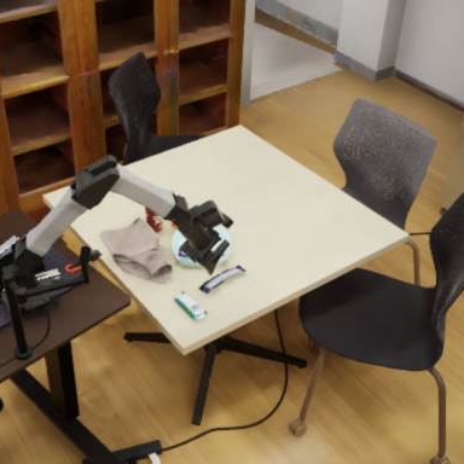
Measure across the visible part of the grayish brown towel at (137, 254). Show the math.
Real span ≈ 14.6 cm
Edge pixels: (118, 266), (158, 242)
Apparent span = √((158 - 118)² + (266 - 242)²) = 47 px
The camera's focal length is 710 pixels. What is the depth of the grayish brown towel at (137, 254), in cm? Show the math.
Distance = focal length × real span / apparent span = 710 × 14.6 / 47 = 220.6 cm
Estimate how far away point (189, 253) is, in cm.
200.9
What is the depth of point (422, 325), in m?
2.42
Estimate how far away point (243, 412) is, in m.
2.63
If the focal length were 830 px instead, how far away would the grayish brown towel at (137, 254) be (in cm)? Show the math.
Distance = focal length × real span / apparent span = 830 × 14.6 / 47 = 257.8 cm
